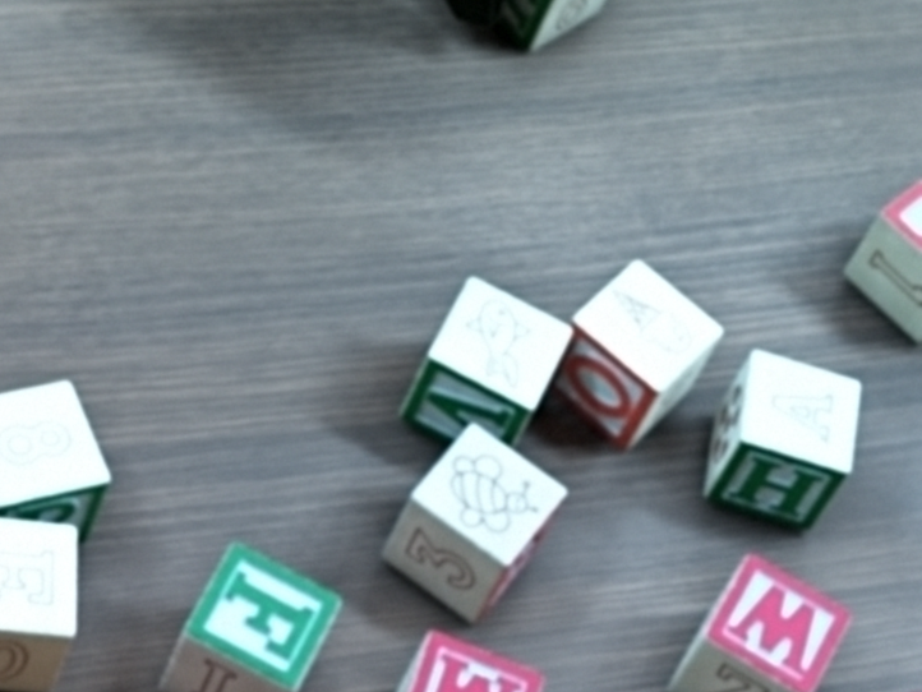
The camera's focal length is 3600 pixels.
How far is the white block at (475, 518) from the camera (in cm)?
91.1
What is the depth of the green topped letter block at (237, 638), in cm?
85.0
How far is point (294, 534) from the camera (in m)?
0.917
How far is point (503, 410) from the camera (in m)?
0.924
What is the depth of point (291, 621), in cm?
86.5
